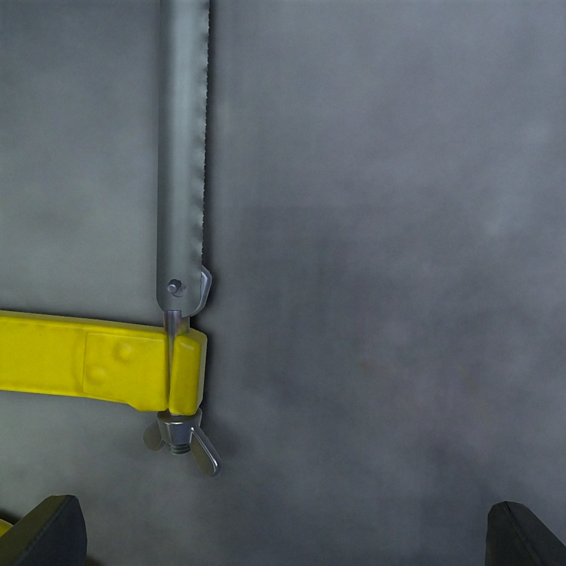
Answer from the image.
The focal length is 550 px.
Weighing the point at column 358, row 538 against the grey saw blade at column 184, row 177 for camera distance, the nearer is the grey saw blade at column 184, row 177.
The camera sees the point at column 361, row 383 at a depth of one hundred forty-two millimetres.
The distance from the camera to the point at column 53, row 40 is one hundred twenty-seven millimetres.
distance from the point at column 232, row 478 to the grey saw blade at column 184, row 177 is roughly eighty-two millimetres
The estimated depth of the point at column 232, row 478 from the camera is one hundred forty-nine millimetres.
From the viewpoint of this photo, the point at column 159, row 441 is one hundred thirty-eight millimetres away.
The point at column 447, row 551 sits one hundred fifty-two millimetres from the camera.
